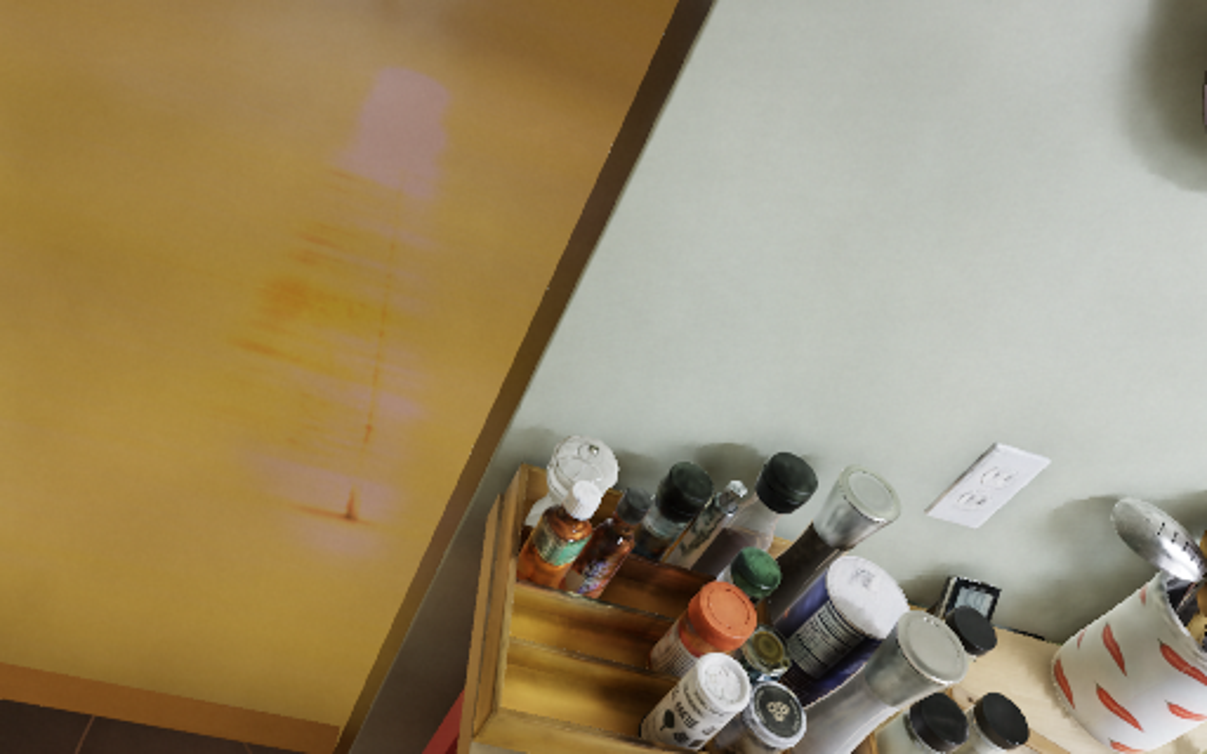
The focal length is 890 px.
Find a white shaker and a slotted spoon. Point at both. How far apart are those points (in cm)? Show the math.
White shaker: at (682, 715), depth ≈ 71.3 cm
Slotted spoon: at (1163, 540), depth ≈ 86.9 cm
Offset in the image plane ≈ 49.7 cm
Depth offset = 86.9 - 71.3 = 15.6 cm
Total distance = sqrt(offset in the image plane^2 + depth offset^2) = sqrt(49.7^2 + 15.6^2) = 52.1 cm
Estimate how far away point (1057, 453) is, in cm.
87.1
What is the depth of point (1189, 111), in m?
0.63
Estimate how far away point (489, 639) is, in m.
0.77
